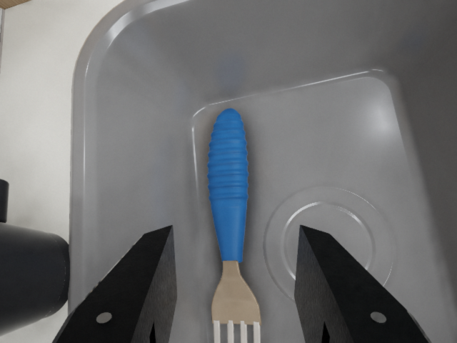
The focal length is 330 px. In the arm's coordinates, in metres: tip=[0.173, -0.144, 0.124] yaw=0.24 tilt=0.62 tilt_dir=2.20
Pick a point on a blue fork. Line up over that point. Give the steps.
Blue fork: pixel (231, 165)
Spot straight below the gripper: (273, 255)
Offset right in the picture ≈ -0.018 m
Offset up in the picture ≈ 0.046 m
Picture right, in the arm's axes = (cos(yaw), sin(yaw)) = (cos(0.24), sin(0.24)) = (0.971, 0.238)
Picture up, in the arm's axes = (-sin(yaw), cos(yaw)) = (-0.238, 0.971)
Move = offset right · picture right + offset up · picture up = -0.018 · (0.971, 0.238) + 0.046 · (-0.238, 0.971) = (-0.028, 0.040) m
New position = tip + move = (0.173, -0.144) + (-0.028, 0.040) = (0.145, -0.104) m
Distance to move = √((-0.028)² + 0.040²) = 0.049 m
Lined up before the move (within 0.02 m)? 0.049 ≥ 0.02, so no
